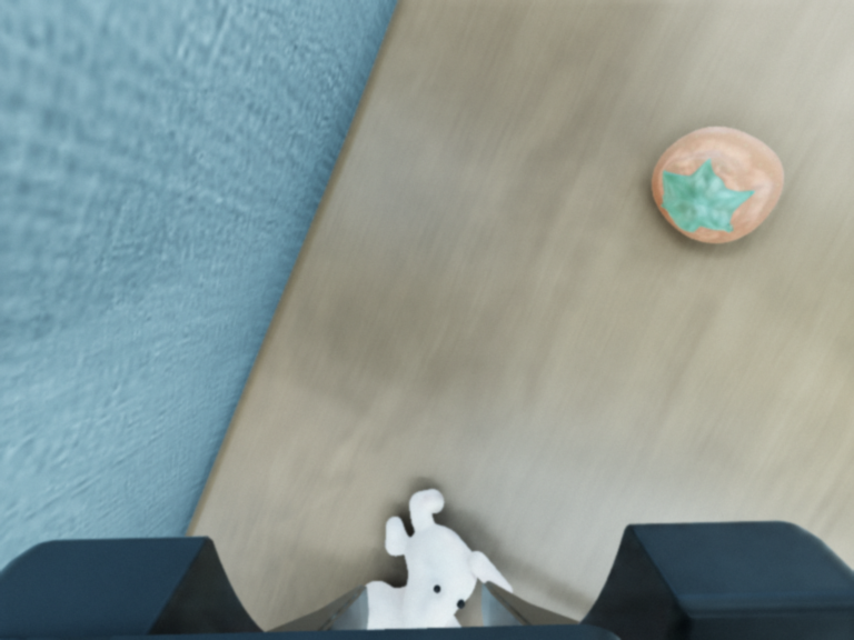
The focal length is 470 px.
The toy fruit is positioned to the gripper's right.
To line the gripper up with the spot at column 341, row 269, it should move 3.7 centimetres to the left and 7.8 centimetres up.
Along the camera's viewing axis, the toy fruit is 16.2 centimetres out.
The horizontal offset in the image from the tool tip to the spot at column 727, row 153 is 10.6 centimetres to the right.
